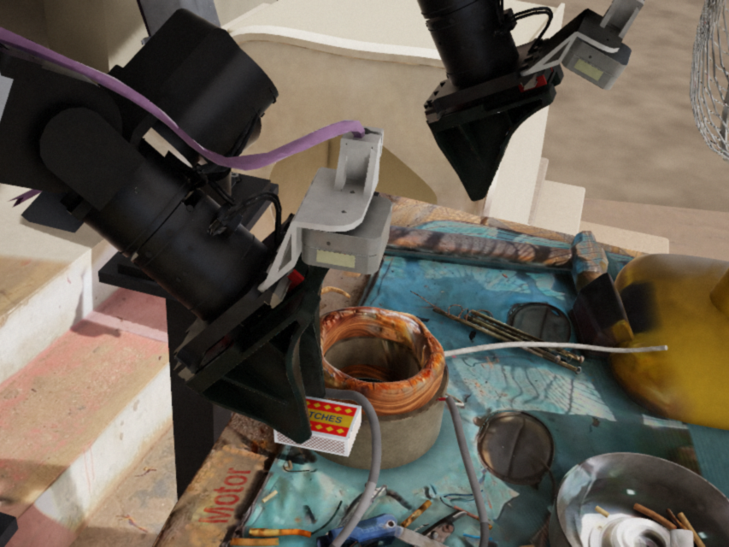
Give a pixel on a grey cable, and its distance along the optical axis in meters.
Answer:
(362, 399), 0.628 meters

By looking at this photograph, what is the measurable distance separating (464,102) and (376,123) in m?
0.82

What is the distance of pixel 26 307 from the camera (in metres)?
1.69

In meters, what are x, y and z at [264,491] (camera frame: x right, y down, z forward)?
(-0.073, 0.159, 0.651)

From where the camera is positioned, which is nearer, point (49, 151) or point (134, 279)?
point (49, 151)

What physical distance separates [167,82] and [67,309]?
1.45 metres

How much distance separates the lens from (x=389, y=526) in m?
0.62

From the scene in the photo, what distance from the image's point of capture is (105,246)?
1.88 meters

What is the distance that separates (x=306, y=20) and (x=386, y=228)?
1.25 m

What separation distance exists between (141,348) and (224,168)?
54.11 inches

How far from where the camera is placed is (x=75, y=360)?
176.6 centimetres

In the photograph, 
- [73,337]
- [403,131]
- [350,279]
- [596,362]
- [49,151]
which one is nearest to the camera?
[49,151]

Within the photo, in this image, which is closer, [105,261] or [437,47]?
[437,47]

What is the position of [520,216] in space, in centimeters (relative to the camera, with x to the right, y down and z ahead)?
(33.2, -12.1, 192.1)

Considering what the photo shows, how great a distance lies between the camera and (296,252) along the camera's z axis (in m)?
0.46

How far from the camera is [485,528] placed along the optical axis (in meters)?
0.61

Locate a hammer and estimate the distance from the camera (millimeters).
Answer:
(436, 244), 912 millimeters

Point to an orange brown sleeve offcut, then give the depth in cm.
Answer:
(281, 532), 61.7 cm

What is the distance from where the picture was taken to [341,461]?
676mm

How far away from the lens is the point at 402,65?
1.46 metres
